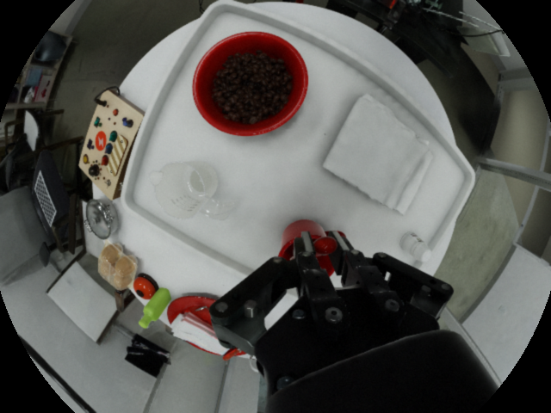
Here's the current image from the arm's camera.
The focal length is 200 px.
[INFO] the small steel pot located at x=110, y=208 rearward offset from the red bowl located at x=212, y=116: 3.4 in
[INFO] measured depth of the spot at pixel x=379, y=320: 2.5 in
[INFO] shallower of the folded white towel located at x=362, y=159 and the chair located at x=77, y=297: the folded white towel
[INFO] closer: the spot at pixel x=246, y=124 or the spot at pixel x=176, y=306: the spot at pixel x=246, y=124
